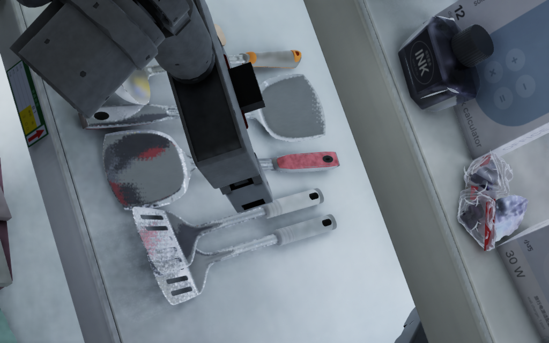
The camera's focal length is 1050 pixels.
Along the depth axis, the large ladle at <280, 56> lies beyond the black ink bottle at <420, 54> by 57 centimetres.
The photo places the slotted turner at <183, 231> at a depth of 115 centimetres.
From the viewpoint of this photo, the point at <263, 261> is 123 centimetres away.
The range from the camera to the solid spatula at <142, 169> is 114 centimetres.
